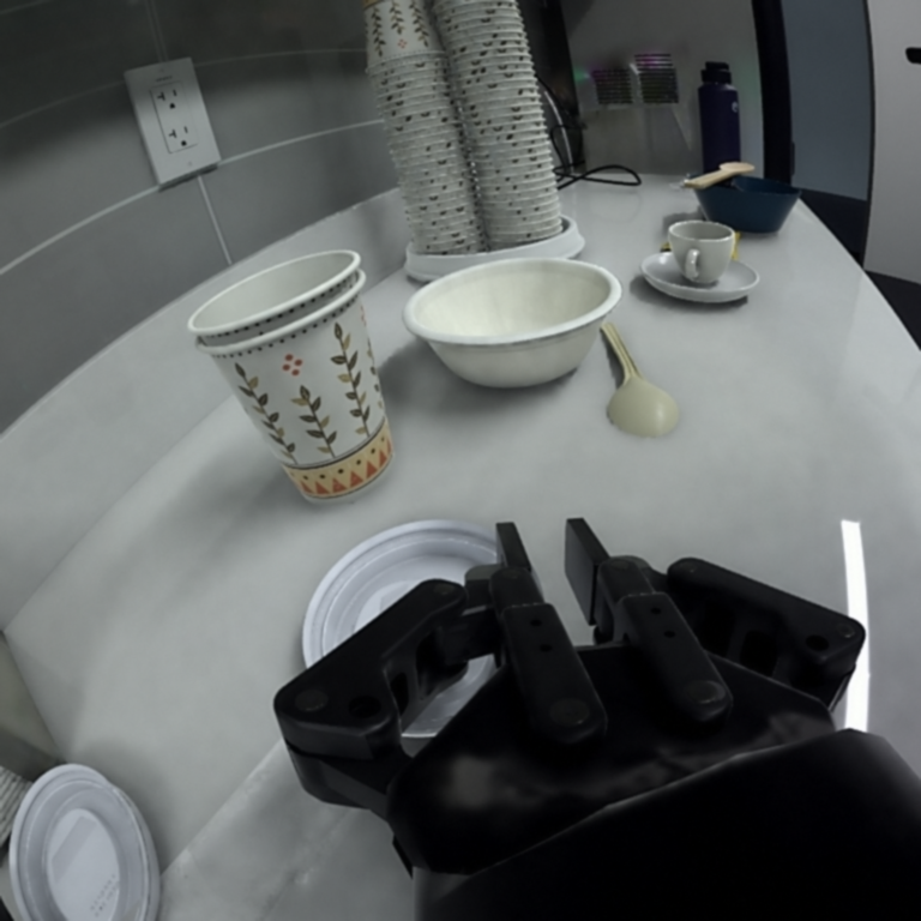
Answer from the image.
Query: What's the move from fingertips to the cream plastic spoon at (632, 398), per gripper axis in centimetres? Roughly is fine.
Result: Go 8 cm to the right, 4 cm up and 11 cm forward.
Query: how much distance between gripper fingers and the small white cup at (697, 246)
In centimetres, please. Roughly is fine.
Result: It measures 33 cm.
Query: Identify whether the patterned paper cup at (281, 372) is left or right of the gripper in the image.
Result: left
Query: I want to touch pixel (661, 427). How should I move, in my own frame in centimetres? Roughly is fine.
Result: Travel 9 cm to the right, 2 cm up and 9 cm forward.
Query: From the wrist cam's point of view, where is pixel (837, 437) relative to the gripper's aim, horizontally and vertically in centimetres? Roughly is fine.
Result: Go 20 cm to the right and 3 cm up.
Query: For this frame, decide whether the end effector is aligned with the white bowl at (499, 314) to within 4.2 cm. Yes or no?
Result: No.
Query: The gripper tips — how far from pixel (500, 389) in centimetres? Roughly is fine.
Result: 17 cm in a straight line.
Query: If the end effector travels 2.8 cm straight along where it's pointed, does it stop short of the patterned paper cup at (281, 372)? Yes or no?
Result: Yes.
